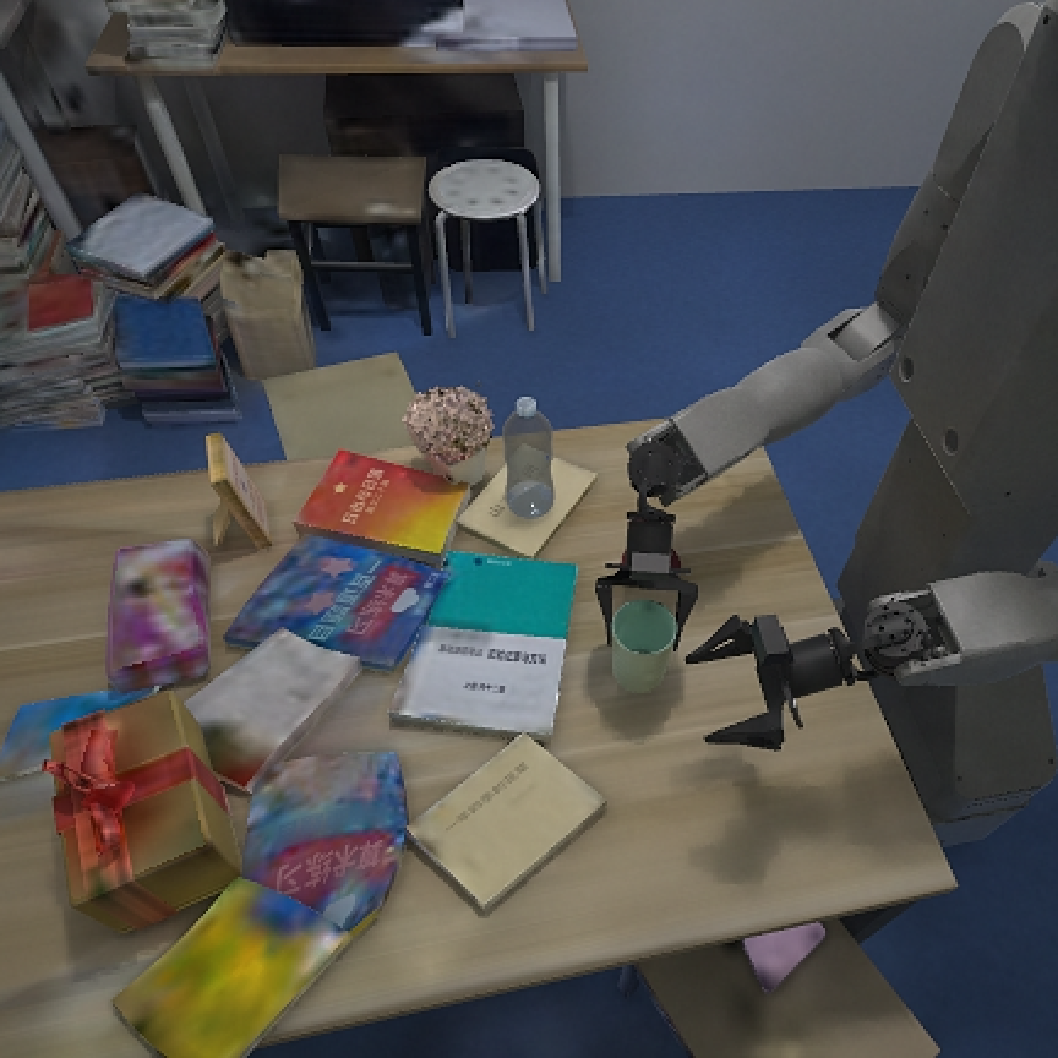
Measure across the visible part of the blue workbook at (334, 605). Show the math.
Physical size ≈ 23.3 cm
Endpoints: (260, 587), (420, 626)
Size in the image = √((420 - 260)² + (626 - 587)²) = 165 px
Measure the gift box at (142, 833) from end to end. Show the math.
Physical size ≈ 23.0 cm
Endpoints: (106, 713), (168, 916)
Size in the image = √((168 - 106)² + (916 - 713)²) = 212 px
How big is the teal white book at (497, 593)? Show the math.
Physical size ≈ 18.4 cm
Endpoints: (443, 588), (572, 602)
Size in the image = √((572 - 443)² + (602 - 588)²) = 130 px
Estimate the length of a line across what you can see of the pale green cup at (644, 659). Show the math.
Physical size ≈ 11.9 cm
Endpoints: (644, 600), (644, 693)
Size in the image = 693 - 600 = 93 px
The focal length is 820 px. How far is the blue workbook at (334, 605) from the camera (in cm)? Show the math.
Depth = focal length · physical size / size in the image = 820 · 23.3 / 165 = 115.8 cm
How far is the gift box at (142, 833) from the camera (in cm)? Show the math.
Depth = focal length · physical size / size in the image = 820 · 23.0 / 212 = 89.0 cm
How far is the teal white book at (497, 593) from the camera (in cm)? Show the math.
Depth = focal length · physical size / size in the image = 820 · 18.4 / 130 = 116.1 cm
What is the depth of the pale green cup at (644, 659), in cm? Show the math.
Depth = focal length · physical size / size in the image = 820 · 11.9 / 93 = 104.9 cm
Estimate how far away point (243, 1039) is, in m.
0.82
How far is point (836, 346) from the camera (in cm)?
115.9
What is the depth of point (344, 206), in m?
2.28
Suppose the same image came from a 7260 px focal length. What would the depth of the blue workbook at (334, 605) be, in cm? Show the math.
Depth = focal length · physical size / size in the image = 7260 · 23.3 / 165 = 1025.2 cm
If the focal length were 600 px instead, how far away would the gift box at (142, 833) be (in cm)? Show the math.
Depth = focal length · physical size / size in the image = 600 · 23.0 / 212 = 65.1 cm
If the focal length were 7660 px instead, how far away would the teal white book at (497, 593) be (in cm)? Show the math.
Depth = focal length · physical size / size in the image = 7660 · 18.4 / 130 = 1084.2 cm
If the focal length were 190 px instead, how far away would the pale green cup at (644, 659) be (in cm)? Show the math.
Depth = focal length · physical size / size in the image = 190 · 11.9 / 93 = 24.3 cm
